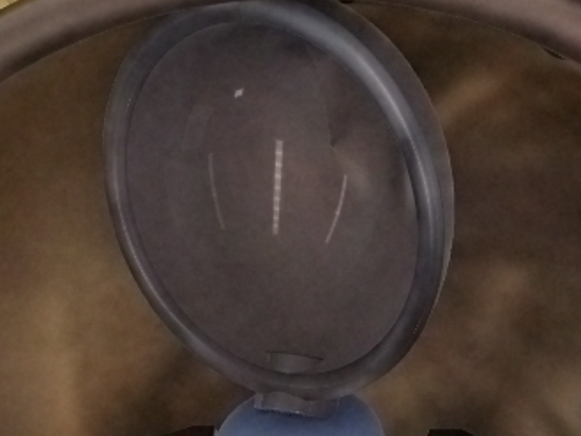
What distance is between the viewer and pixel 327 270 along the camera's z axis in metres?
0.124

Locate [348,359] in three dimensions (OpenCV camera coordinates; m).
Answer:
(0.005, 0.013, 0.115)

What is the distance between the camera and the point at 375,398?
6.24 inches

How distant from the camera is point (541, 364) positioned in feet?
0.493

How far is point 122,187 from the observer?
0.115 metres

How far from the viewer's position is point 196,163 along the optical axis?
0.122 m

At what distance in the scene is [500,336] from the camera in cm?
15.1

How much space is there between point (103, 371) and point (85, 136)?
0.033 metres

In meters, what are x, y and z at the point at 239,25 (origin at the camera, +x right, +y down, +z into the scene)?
(-0.004, -0.017, 0.111)

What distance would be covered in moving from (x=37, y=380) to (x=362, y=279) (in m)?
0.048

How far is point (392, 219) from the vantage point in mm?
120

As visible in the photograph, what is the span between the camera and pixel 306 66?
0.386 feet

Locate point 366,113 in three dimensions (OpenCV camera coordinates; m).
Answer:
(0.007, -0.010, 0.118)

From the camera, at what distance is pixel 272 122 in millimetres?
123
